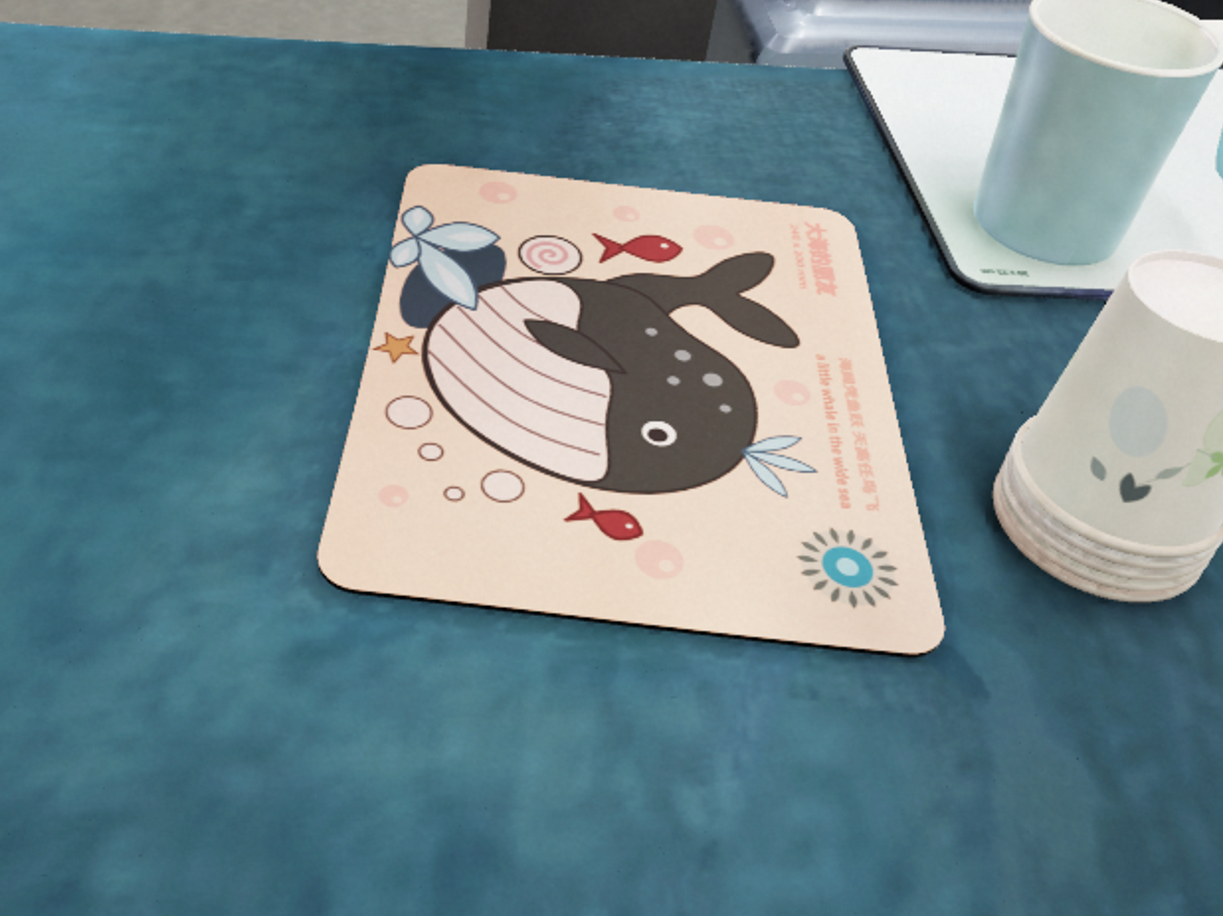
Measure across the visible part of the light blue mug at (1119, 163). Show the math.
Actual size ≈ 11.4 cm
Edge pixels: (1091, 264), (1166, 4)
Apparent size = sqrt((1166 - 1091)^2 + (264 - 4)^2) = 271 px
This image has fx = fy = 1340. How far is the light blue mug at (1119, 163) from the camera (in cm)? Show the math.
Depth = focal length * actual size / apparent size = 1340 * 11.4 / 271 = 56.4 cm
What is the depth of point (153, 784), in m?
0.37
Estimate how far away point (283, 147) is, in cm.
62.0
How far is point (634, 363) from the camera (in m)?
0.52
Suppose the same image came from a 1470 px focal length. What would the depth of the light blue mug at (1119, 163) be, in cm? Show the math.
Depth = focal length * actual size / apparent size = 1470 * 11.4 / 271 = 61.8 cm
